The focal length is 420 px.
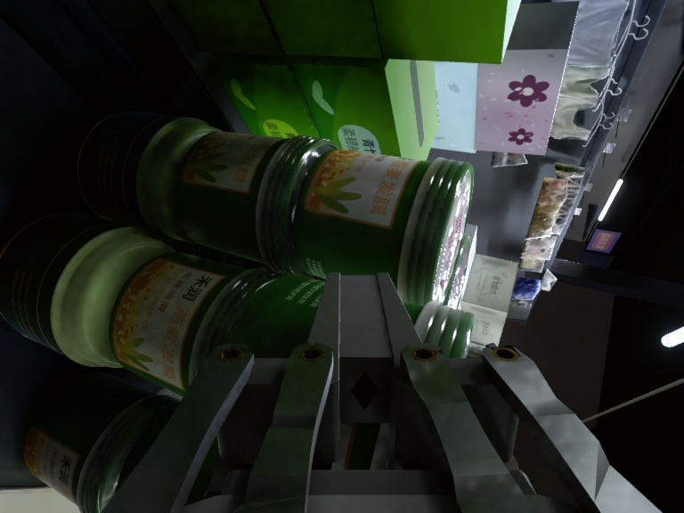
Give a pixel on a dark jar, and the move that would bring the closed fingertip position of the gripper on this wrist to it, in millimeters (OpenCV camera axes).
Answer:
(130, 162), offset (-151, -82, 127)

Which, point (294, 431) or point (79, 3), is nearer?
point (294, 431)

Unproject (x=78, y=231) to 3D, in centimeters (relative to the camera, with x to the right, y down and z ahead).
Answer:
(-17.2, -1.7, 27.6)

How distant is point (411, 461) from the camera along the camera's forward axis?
10.4cm

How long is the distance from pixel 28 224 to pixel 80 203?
42 millimetres

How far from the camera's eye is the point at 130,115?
32.0cm

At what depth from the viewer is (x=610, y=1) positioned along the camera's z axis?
1514mm

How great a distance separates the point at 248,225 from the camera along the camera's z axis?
269mm

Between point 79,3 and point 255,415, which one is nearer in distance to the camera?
point 255,415

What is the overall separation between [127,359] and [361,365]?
21.1 cm

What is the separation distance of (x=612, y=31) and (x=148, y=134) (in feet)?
6.263

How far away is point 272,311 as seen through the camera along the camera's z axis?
0.179m

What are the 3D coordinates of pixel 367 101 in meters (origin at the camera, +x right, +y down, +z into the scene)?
(0.021, -0.129, 0.349)

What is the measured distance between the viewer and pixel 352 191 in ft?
0.805

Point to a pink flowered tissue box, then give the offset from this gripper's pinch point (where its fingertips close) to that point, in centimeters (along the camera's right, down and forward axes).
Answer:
(517, 94), offset (22.8, -23.4, 40.2)

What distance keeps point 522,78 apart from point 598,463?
1.874 feet

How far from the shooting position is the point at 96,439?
0.989 feet

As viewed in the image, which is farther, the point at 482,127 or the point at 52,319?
the point at 482,127

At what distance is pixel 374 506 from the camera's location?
6.7cm
